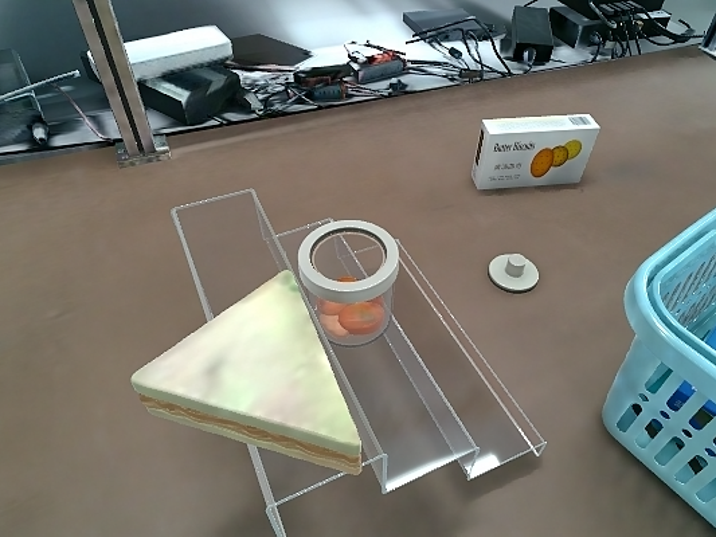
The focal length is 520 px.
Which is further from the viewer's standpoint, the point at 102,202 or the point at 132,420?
the point at 102,202

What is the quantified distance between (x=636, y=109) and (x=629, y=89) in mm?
77

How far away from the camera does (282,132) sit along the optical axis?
853 millimetres

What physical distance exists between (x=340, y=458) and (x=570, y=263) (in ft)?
1.52

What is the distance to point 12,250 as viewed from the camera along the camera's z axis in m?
0.66

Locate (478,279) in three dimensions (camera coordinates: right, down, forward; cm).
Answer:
(14.7, 1.4, 63.2)

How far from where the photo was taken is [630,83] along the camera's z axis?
988mm

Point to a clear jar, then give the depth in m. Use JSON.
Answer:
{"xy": [341, 308], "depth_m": 0.405}

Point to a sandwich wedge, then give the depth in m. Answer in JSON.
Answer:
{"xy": [273, 404], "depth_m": 0.299}

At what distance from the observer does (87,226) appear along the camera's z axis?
0.70m

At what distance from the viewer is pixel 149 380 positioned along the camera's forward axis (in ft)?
1.02

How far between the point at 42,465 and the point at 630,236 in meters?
0.71

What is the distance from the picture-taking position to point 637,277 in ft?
1.28

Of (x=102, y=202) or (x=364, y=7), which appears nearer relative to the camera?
(x=102, y=202)

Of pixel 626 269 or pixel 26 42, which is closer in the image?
pixel 626 269

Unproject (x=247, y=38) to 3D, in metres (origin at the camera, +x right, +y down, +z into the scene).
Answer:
(-0.226, -0.474, 1.083)

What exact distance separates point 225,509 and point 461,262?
1.254ft

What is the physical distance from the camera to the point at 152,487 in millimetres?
460

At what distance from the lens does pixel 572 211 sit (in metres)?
0.72
